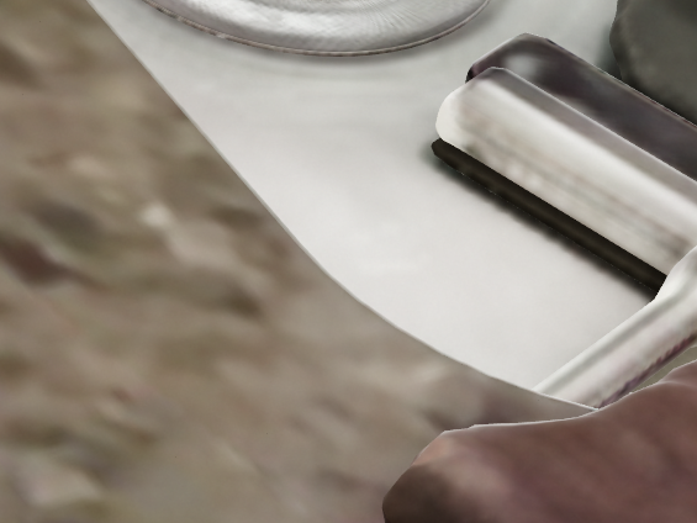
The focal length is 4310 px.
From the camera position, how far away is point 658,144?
849 mm

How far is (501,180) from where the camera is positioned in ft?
2.764

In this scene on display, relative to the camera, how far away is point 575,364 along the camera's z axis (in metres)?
0.785

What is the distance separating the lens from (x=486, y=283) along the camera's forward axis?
82.2cm

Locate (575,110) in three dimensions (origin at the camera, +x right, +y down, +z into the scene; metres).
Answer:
(0.045, -0.030, 0.851)

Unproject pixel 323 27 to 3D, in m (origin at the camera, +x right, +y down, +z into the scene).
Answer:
(-0.005, -0.048, 0.884)

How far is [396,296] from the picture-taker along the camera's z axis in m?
0.815

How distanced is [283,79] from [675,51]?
80 mm

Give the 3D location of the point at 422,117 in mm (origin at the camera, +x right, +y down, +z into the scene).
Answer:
(15, -29, 861)

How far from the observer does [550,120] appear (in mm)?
846

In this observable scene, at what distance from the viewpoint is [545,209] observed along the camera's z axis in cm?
83.8

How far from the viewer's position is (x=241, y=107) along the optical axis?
0.853 m

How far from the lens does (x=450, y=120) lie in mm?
846
